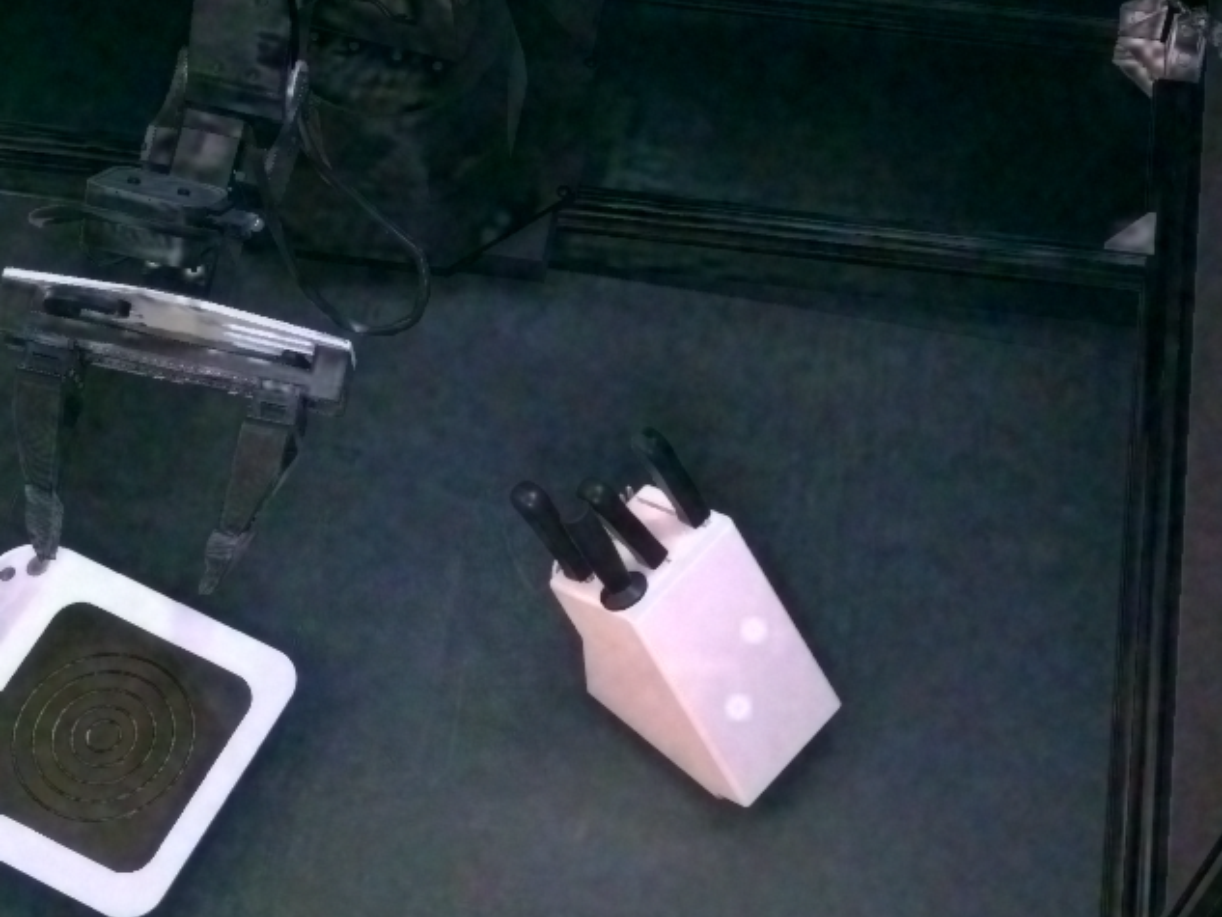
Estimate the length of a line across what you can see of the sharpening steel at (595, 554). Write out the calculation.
True size ≈ 5.6 cm
Edges: (561, 510), (633, 604)
Size in pixels = sqrt((633 - 561)^2 + (604 - 510)^2) = 118 px
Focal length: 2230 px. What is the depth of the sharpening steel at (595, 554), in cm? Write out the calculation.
Distance = focal length * true size / size in pixels = 2230 * 5.6 / 118 = 105.8 cm
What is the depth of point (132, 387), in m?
1.208
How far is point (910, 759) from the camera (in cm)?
112.7
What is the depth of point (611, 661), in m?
1.068
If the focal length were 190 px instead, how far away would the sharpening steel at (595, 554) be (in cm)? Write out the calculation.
Distance = focal length * true size / size in pixels = 190 * 5.6 / 118 = 9.0 cm
